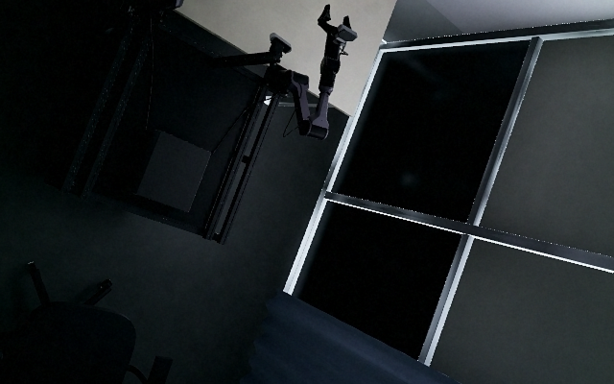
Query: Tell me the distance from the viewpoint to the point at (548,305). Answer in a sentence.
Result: It's 231 centimetres away.
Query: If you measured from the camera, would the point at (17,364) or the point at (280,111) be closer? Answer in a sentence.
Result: The point at (17,364) sits closer.
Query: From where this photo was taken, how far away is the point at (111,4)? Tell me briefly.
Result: 273 centimetres.
